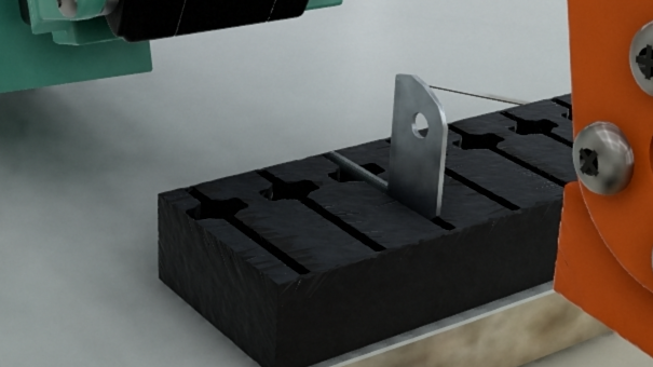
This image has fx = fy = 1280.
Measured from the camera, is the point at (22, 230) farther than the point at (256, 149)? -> No
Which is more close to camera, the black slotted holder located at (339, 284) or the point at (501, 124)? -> The black slotted holder located at (339, 284)
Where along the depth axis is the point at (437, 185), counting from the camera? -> 0.213 m
